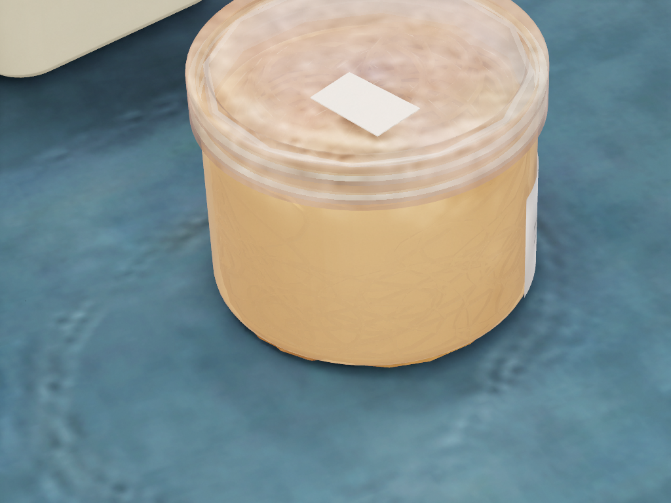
Depth estimate for the spot at pixel [14, 40], please. Report lengths in m. Roughly is fine.

0.59

Find the depth of the spot at pixel [404, 110]. Report lengths in m. Roughly is fine.

0.48

I want to know how far the spot at pixel [130, 0] is from the camera. Report lengths in m. Roughly is fine.

0.61

how far the spot at pixel [14, 40] from the spot at pixel [404, 110]
Report lengths in m. Roughly is fine.

0.15

